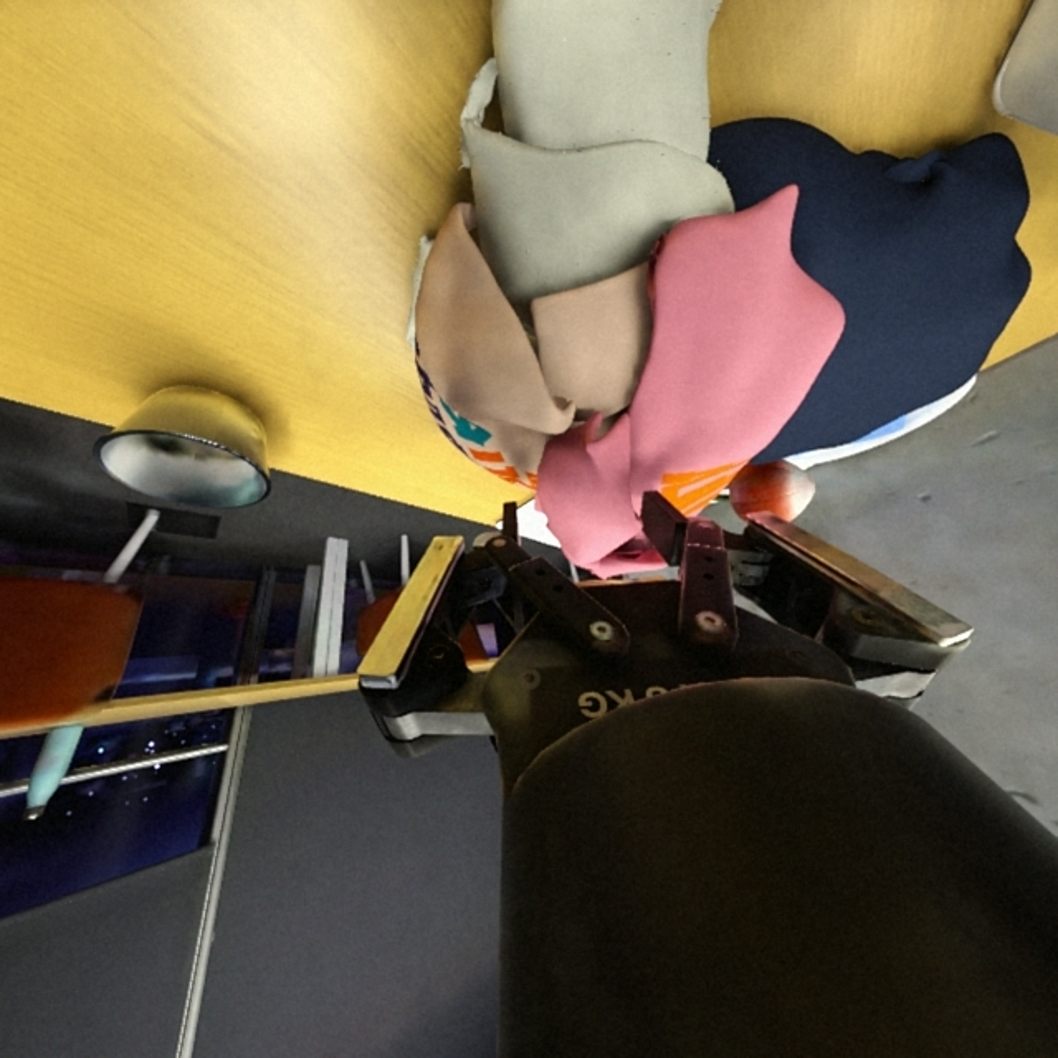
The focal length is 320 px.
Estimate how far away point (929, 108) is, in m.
0.162
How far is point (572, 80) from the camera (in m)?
0.096
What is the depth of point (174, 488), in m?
0.225
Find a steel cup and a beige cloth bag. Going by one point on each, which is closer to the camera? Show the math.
Steel cup: pixel (225, 463), depth ~ 24.8 cm
Beige cloth bag: pixel (476, 336), depth ~ 11.4 cm
Depths: 11.4 < 24.8
Answer: beige cloth bag
